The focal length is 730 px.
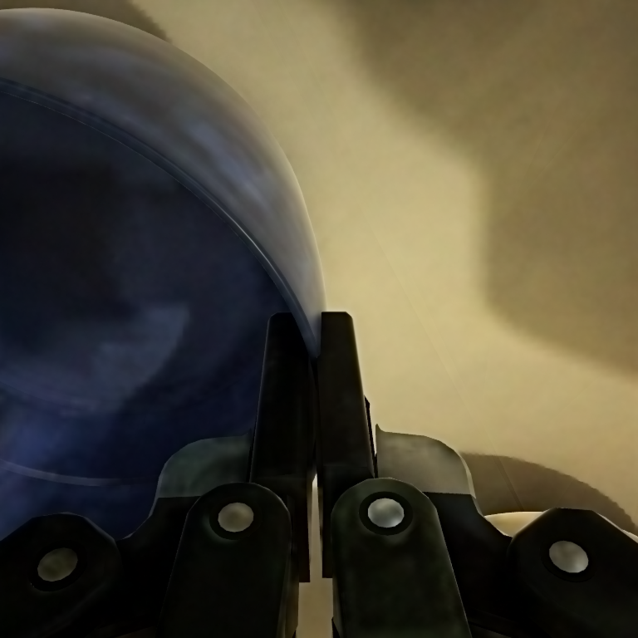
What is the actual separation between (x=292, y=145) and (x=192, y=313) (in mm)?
55

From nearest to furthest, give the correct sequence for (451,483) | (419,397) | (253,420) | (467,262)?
(451,483)
(253,420)
(467,262)
(419,397)

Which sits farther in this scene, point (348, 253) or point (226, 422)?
point (348, 253)

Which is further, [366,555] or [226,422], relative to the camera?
[226,422]

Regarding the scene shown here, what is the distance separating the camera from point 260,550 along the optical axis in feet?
0.25

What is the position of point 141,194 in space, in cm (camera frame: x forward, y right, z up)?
(14.6, -3.6, 2.5)

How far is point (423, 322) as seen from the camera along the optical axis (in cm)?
21.8

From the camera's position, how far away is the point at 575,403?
0.23 meters

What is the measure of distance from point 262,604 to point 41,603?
2.2cm

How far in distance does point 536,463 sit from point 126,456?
0.14 meters

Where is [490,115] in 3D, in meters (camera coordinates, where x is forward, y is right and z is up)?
(0.181, 0.043, 0.051)

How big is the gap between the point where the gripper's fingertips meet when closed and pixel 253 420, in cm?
3.9

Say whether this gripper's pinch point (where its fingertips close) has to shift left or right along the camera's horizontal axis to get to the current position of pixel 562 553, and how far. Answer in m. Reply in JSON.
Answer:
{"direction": "right", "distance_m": 0.025}

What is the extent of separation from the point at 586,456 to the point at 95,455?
0.16m

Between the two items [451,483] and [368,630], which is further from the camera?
[451,483]

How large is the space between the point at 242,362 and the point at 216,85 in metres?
0.07

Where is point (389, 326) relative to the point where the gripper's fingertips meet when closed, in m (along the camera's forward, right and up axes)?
(0.095, 0.022, 0.004)

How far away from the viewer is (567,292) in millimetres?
209

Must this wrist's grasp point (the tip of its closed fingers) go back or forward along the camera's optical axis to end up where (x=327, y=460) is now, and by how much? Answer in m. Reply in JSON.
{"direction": "back", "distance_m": 0.035}

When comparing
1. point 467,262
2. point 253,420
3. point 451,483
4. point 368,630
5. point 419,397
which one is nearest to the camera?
point 368,630

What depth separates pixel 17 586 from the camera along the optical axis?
0.07m

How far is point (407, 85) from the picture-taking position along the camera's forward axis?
17.8 cm

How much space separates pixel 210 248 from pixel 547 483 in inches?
6.34

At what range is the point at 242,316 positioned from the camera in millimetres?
162

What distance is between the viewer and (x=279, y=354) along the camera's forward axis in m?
0.11

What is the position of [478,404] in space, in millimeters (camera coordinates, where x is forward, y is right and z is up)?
(235, 51, -27)

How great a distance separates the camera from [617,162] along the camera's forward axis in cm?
18.7
